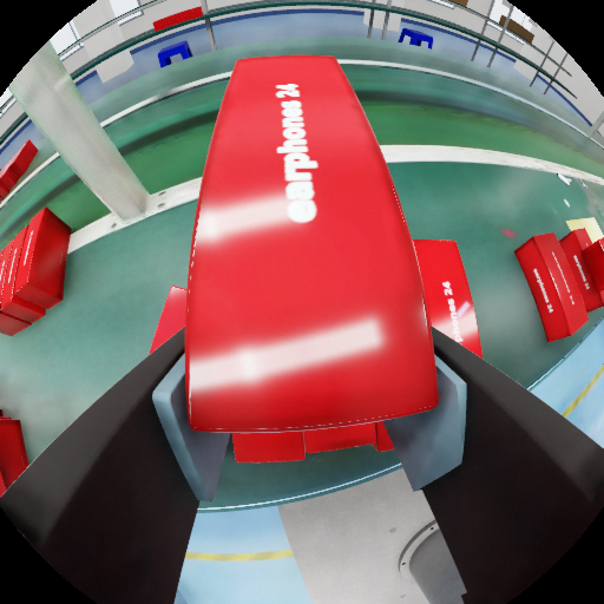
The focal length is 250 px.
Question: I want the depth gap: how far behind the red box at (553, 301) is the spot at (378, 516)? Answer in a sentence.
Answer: The depth gap between the red box at (553, 301) and the farther spot at (378, 516) is 113 millimetres.

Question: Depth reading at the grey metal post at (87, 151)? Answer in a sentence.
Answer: The scene depth at the grey metal post at (87, 151) is 140 millimetres.

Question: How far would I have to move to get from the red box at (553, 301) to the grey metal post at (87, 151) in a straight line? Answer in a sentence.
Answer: The estimated distance from the grey metal post at (87, 151) to the red box at (553, 301) is 501 millimetres.

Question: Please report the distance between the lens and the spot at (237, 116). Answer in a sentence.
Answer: The image puts the spot at (237, 116) at a depth of 51 millimetres.

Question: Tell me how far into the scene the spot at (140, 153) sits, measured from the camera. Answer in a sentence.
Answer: In this image, the depth of the spot at (140, 153) is roughly 307 millimetres.

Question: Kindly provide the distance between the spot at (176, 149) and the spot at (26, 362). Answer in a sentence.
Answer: As the crow flies, the spot at (176, 149) to the spot at (26, 362) is 394 millimetres.

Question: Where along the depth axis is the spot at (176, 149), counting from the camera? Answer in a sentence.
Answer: The spot at (176, 149) is at a depth of 302 millimetres.

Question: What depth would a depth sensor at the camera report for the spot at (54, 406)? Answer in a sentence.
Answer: The estimated depth of the spot at (54, 406) from the camera is 180 millimetres.

